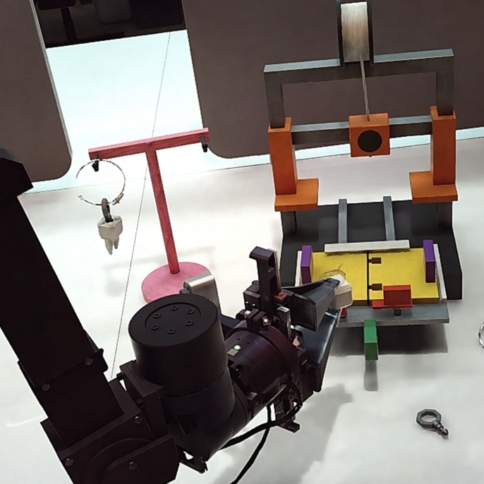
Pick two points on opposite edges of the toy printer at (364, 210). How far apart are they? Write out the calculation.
Real span ~ 35.5 cm
Edges: (356, 2), (371, 360)
Span in pixels = sqrt((371 - 356)**2 + (360 - 2)**2) = 358 px
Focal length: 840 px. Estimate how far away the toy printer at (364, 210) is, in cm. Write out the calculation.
Distance from the camera = focal length * real span / span in pixels = 840 * 35.5 / 358 = 83.3 cm
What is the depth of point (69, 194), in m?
1.24
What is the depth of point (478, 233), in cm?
100.6
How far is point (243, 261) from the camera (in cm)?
102.1
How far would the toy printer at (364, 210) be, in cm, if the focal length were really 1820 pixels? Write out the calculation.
Distance from the camera = focal length * real span / span in pixels = 1820 * 35.5 / 358 = 180.5 cm
